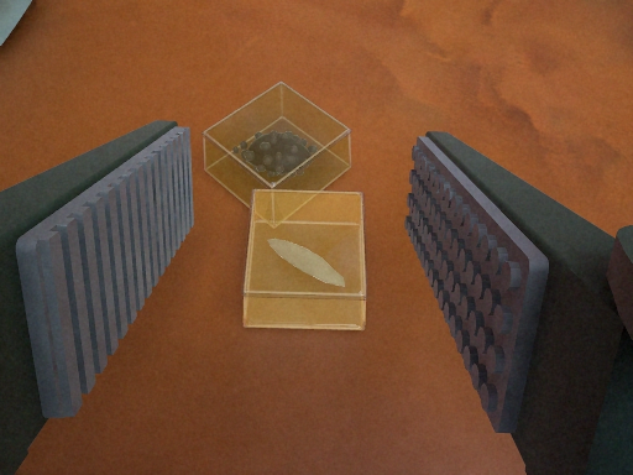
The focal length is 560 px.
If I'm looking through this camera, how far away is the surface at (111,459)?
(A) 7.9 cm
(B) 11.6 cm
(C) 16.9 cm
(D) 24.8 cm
B
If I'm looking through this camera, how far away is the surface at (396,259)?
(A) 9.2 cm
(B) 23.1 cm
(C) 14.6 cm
C
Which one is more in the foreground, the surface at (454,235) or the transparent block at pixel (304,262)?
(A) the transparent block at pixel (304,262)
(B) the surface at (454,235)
B
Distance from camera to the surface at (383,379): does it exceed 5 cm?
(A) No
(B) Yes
B
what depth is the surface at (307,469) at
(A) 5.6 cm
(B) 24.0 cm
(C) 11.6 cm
C
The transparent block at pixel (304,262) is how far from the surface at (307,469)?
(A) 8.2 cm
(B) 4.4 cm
B
